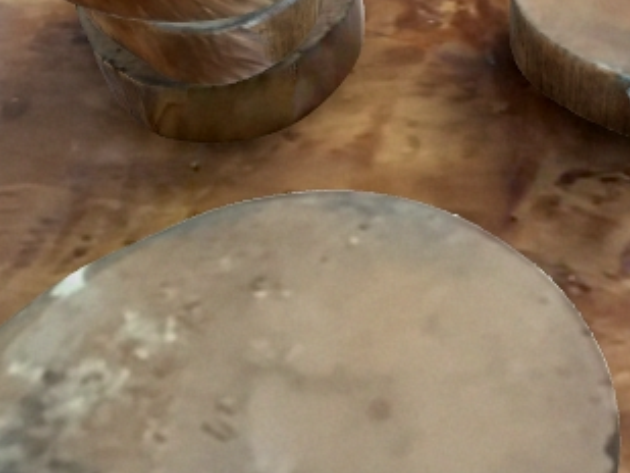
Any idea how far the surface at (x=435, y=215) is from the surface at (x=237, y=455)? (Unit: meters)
Approximately 0.038 m.
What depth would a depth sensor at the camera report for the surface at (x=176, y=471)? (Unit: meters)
Looks like 0.102 m.
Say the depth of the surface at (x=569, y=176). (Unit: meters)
The surface at (x=569, y=176) sits about 0.215 m away.
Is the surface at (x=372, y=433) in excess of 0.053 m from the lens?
yes
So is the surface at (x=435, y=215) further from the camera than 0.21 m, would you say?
no
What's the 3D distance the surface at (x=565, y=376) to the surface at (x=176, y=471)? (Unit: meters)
Approximately 0.044 m.
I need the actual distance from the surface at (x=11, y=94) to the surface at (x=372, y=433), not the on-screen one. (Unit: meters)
Around 0.192 m.
